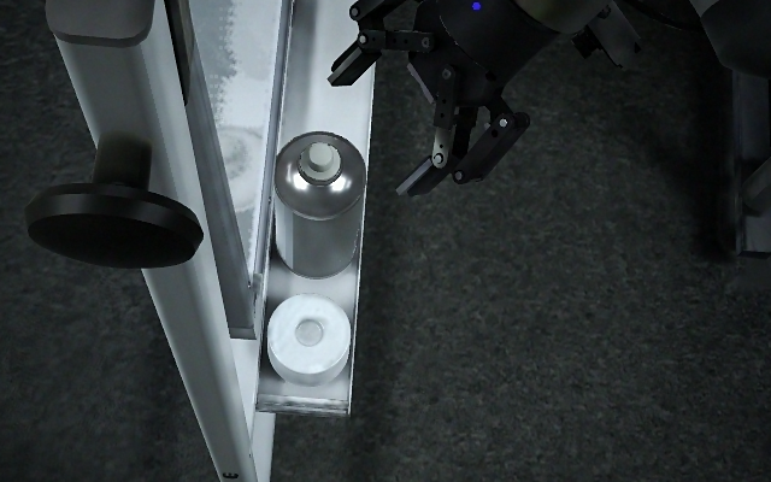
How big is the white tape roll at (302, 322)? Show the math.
Real size ≈ 7.3 cm
Opposite edges: (309, 293), (309, 386)
Size in the image = 386 - 293 = 93 px
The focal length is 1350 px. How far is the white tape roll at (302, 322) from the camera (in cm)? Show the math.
Depth = focal length * real size / size in the image = 1350 * 7.3 / 93 = 106.0 cm
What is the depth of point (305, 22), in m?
1.146
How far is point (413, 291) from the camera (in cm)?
176.7
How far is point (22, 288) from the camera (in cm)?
173.5
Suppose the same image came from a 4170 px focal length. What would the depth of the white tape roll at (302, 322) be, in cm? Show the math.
Depth = focal length * real size / size in the image = 4170 * 7.3 / 93 = 327.3 cm
